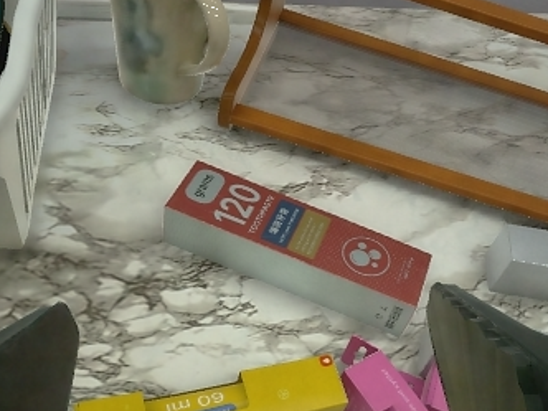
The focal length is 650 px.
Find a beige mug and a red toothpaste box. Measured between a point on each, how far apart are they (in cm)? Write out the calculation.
Beige mug: at (182, 4), depth ≈ 50.9 cm
Red toothpaste box: at (385, 274), depth ≈ 47.3 cm
Offset across the image ≈ 26.0 cm
Depth offset = 50.9 − 47.3 = 3.6 cm
Total distance = √(offset across the image² + depth offset²) = √(26.0² + 3.6²) = 26.2 cm
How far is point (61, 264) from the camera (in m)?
0.470
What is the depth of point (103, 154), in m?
0.542
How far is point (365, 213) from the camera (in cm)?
56.4
